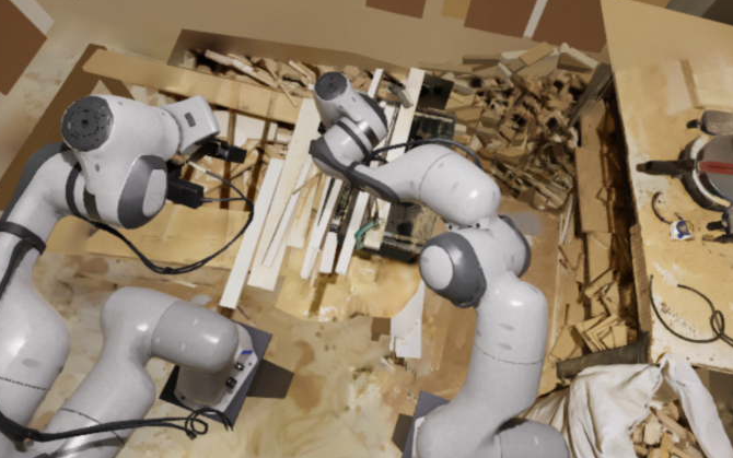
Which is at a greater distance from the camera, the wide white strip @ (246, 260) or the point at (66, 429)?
wide white strip @ (246, 260)
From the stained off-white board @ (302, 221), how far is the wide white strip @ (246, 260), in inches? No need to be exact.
9
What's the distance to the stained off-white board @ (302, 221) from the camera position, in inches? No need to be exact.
58
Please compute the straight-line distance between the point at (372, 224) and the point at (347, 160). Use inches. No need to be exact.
13
